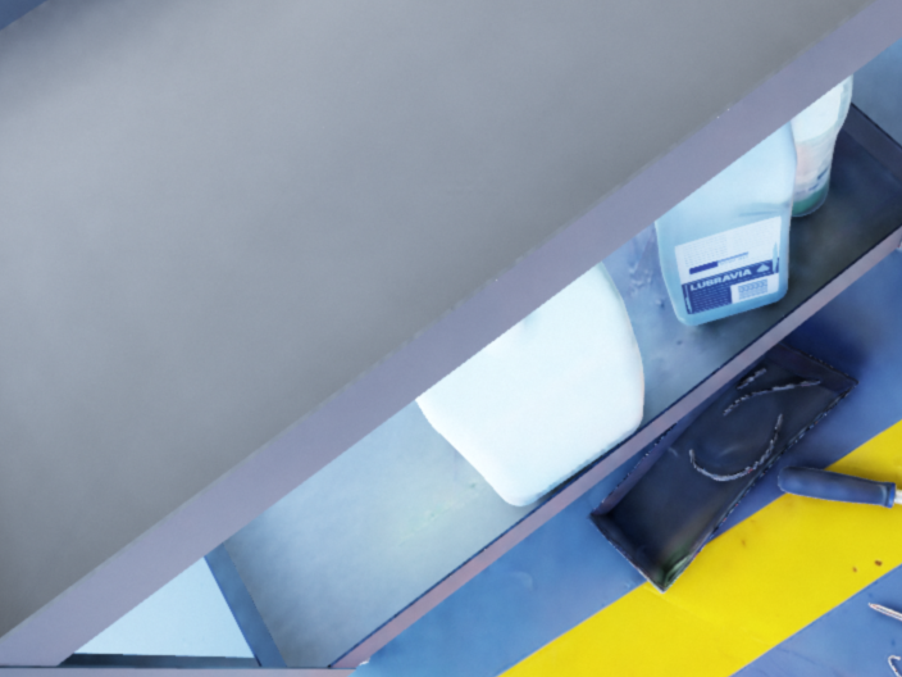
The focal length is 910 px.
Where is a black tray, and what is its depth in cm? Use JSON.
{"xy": [698, 494], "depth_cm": 84.9}
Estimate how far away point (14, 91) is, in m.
0.584
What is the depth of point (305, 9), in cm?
57.1
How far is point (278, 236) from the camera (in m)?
0.507
